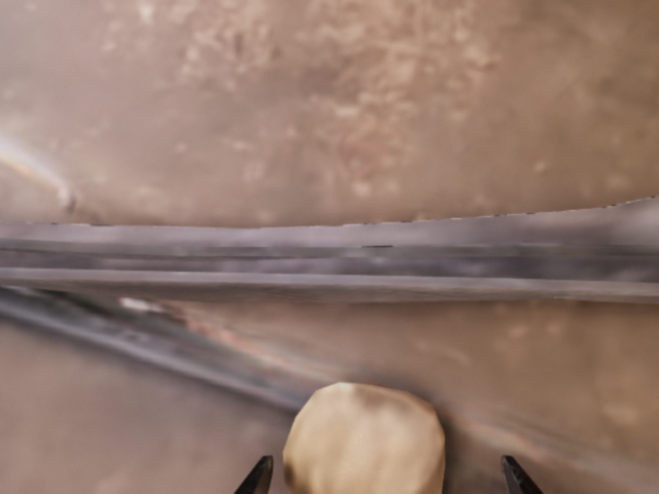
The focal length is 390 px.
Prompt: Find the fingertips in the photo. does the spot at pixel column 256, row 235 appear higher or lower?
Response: Higher.

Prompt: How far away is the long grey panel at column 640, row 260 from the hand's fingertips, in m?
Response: 0.102 m.

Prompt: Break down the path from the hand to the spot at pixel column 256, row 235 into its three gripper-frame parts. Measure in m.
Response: Left 0.048 m, up 0.065 m, forward 0.035 m.

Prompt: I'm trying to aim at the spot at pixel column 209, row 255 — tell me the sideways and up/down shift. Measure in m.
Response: Left 0.055 m, up 0.066 m.

